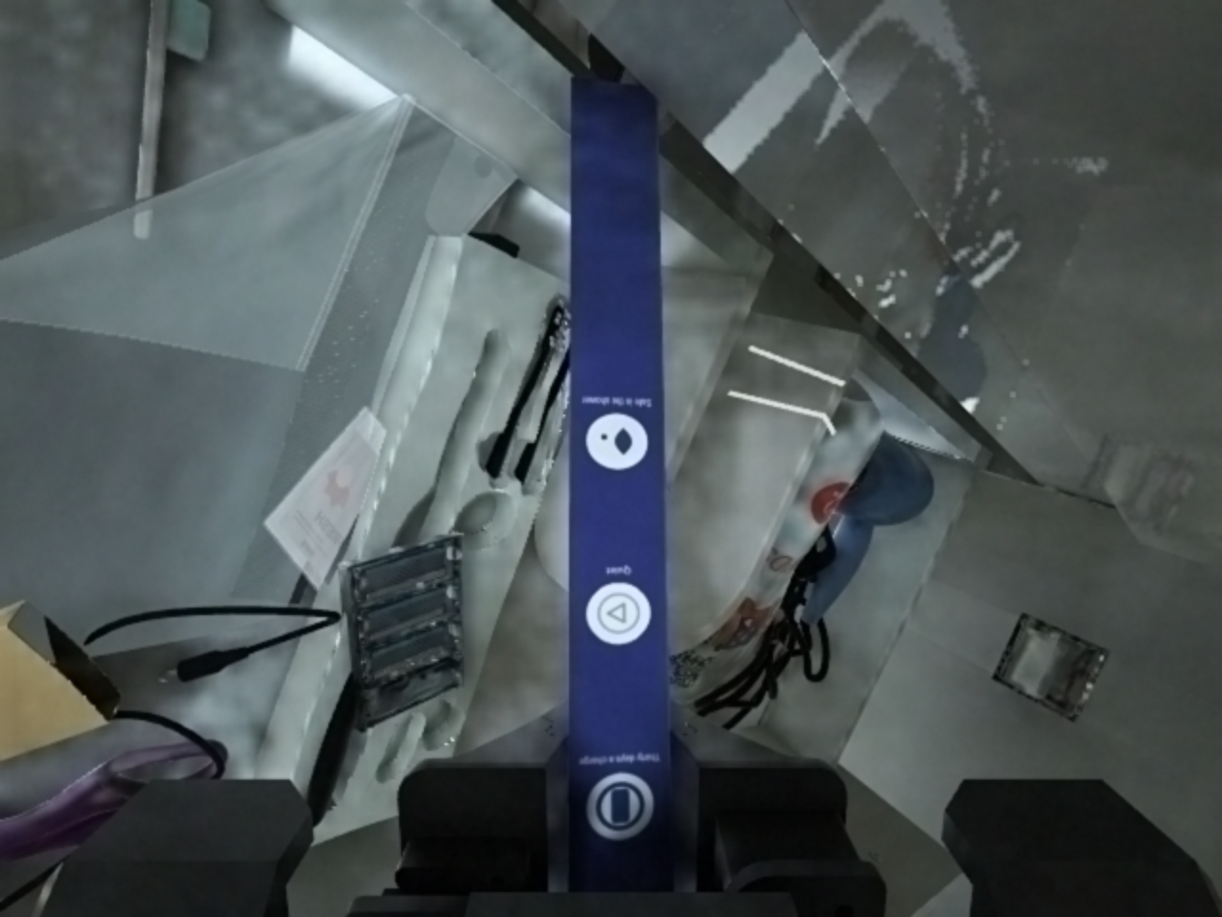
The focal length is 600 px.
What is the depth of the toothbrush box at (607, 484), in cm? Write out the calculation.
Actual span: about 2.4 cm
Endpoints: (569, 484), (666, 484)
Span in the image = 666 - 569 = 97 px
Distance from the camera = focal length * actual span / span in the image = 600 * 2.4 / 97 = 14.8 cm
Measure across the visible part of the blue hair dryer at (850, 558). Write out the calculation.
Actual span: about 28.8 cm
Endpoints: (734, 725), (921, 458)
Span in the image = sqrt((921 - 734)^2 + (725 - 458)^2) = 326 px
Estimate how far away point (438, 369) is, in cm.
23.8
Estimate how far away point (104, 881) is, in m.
0.092
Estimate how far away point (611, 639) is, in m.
0.142
